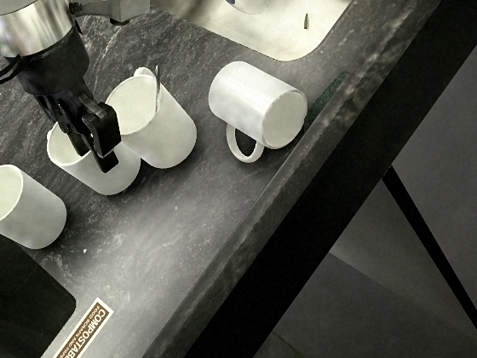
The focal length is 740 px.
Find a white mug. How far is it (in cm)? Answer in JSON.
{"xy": [261, 93], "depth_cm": 75.9}
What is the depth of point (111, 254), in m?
0.854
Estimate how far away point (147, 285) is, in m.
0.811
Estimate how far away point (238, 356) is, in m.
0.698
